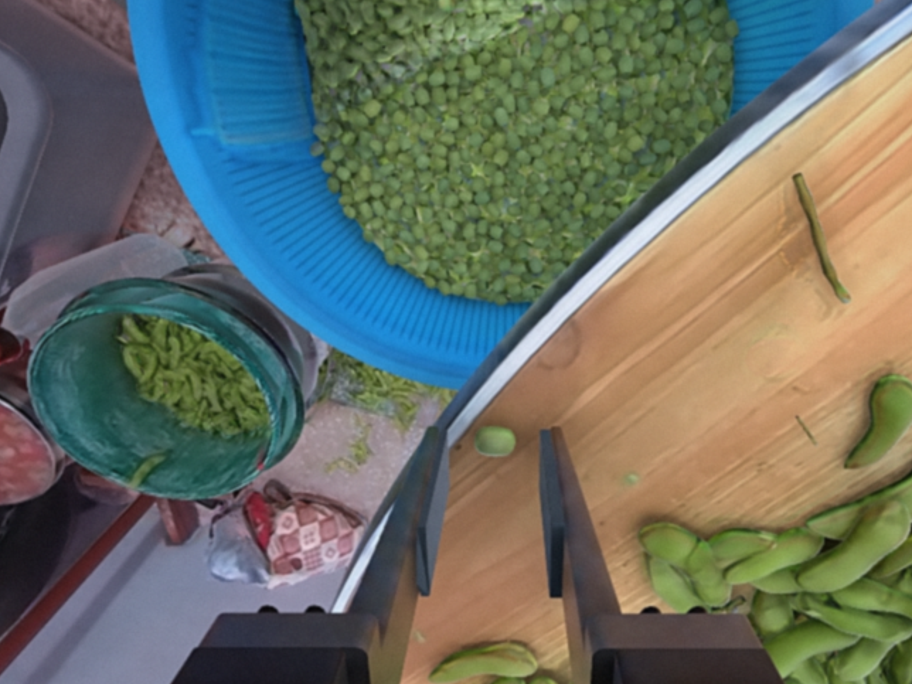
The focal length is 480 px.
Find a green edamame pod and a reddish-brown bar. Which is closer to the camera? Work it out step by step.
Green edamame pod: pixel (873, 545), depth ≈ 16.5 cm
Reddish-brown bar: pixel (0, 659), depth ≈ 74.7 cm
Compare the depths: 16.5 < 74.7
Closer: green edamame pod
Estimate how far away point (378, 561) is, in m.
0.100
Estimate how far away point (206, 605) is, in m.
1.050
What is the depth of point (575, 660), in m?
0.093
